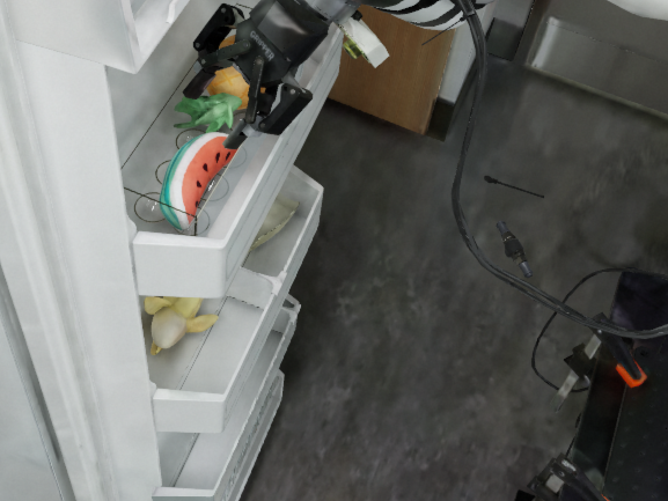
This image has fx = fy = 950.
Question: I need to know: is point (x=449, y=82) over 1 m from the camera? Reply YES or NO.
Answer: YES

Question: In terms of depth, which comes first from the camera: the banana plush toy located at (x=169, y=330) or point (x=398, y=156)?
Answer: the banana plush toy located at (x=169, y=330)

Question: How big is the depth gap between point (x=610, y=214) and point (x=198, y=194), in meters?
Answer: 1.71 m

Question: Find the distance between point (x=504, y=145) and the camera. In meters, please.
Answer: 2.85 m

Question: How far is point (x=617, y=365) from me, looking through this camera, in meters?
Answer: 1.28 m

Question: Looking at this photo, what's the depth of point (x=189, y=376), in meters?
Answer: 1.32 m

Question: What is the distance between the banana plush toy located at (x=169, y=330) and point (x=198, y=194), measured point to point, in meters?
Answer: 0.32 m

